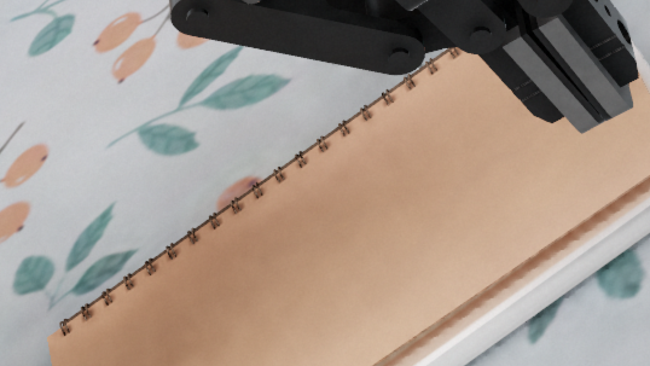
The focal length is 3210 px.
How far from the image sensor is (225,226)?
1.018 meters

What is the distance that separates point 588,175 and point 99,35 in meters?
0.341

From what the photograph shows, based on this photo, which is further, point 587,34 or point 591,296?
point 591,296

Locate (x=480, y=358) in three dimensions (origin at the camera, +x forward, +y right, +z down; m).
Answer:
(0.898, 0.043, 0.049)

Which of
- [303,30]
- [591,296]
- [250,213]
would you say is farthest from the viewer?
[250,213]

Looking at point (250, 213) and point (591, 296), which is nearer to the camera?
point (591, 296)

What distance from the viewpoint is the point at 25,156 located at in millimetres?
1167

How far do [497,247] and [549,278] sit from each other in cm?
2.5

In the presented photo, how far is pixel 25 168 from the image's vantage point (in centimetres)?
115.9

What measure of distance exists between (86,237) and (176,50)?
3.83 inches

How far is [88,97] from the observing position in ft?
3.846

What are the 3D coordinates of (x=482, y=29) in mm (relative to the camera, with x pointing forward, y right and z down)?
(718, 35, -34)

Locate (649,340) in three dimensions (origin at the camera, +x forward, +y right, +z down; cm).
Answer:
(85.6, 8.6, 4.2)

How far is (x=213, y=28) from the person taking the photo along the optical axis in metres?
0.712

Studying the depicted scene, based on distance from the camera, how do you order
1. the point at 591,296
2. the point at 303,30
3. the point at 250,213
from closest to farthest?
the point at 303,30 < the point at 591,296 < the point at 250,213

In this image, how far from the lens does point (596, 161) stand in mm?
913

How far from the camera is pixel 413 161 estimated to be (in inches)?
38.44

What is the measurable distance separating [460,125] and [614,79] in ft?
0.777

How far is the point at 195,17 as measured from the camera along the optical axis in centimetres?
70.7

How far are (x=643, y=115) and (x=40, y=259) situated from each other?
26.7 centimetres

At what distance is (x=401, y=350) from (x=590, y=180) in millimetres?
72

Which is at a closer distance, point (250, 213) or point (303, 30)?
point (303, 30)

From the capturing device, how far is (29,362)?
1.051 m
